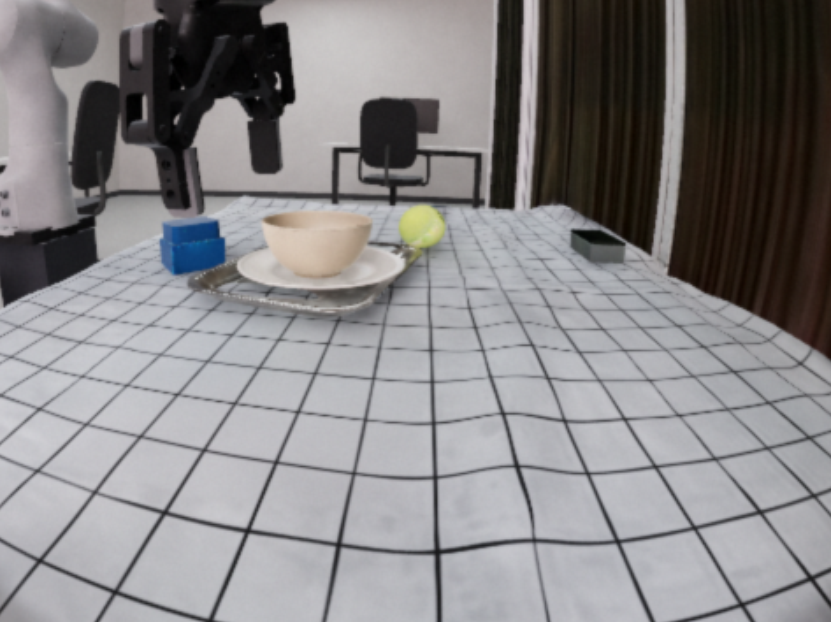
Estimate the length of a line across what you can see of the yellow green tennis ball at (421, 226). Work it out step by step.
Actual size ≈ 6.4 cm
Edges: (399, 226), (445, 226)
Apparent size = 445 - 399 = 46 px
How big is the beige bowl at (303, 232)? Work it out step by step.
Actual size ≈ 10.2 cm
Edges: (267, 245), (367, 245)
Apparent size = 367 - 267 = 100 px
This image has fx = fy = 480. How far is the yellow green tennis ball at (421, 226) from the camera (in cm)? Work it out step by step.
Depth = focal length × actual size / apparent size = 480 × 6.4 / 46 = 66.8 cm
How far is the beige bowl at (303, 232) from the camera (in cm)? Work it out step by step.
Depth = focal length × actual size / apparent size = 480 × 10.2 / 100 = 49.0 cm
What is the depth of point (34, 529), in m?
0.132
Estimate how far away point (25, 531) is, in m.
0.129
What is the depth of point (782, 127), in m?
0.393
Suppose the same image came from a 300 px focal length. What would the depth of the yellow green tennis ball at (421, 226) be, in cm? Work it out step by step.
Depth = focal length × actual size / apparent size = 300 × 6.4 / 46 = 41.7 cm
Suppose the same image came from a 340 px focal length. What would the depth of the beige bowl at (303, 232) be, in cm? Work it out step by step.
Depth = focal length × actual size / apparent size = 340 × 10.2 / 100 = 34.7 cm
